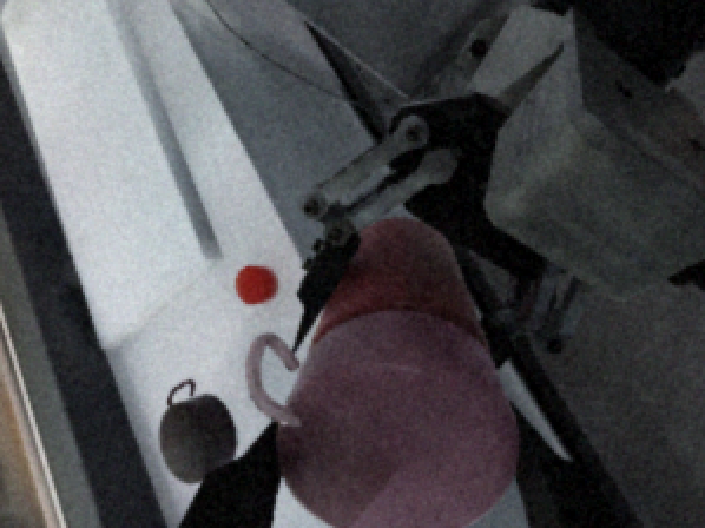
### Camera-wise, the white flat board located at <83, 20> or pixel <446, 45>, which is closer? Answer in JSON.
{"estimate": "white flat board located at <83, 20>"}

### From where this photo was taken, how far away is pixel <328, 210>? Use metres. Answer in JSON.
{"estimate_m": 0.153}

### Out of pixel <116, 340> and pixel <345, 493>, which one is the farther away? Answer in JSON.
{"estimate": "pixel <116, 340>"}

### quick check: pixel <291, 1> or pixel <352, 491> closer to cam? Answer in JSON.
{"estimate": "pixel <352, 491>"}

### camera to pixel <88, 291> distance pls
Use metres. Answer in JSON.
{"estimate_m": 0.453}

